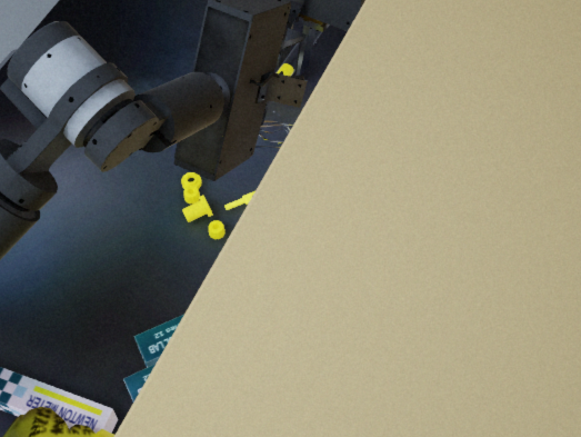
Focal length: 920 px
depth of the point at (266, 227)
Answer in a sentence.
The point at (266, 227) has a depth from the camera of 399 mm.

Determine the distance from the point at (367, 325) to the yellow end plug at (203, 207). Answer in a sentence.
The 3D distance between the point at (367, 325) and the yellow end plug at (203, 207) comes to 646 mm.

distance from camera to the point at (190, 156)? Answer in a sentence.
From the lens, the point at (190, 156) is about 824 mm away.

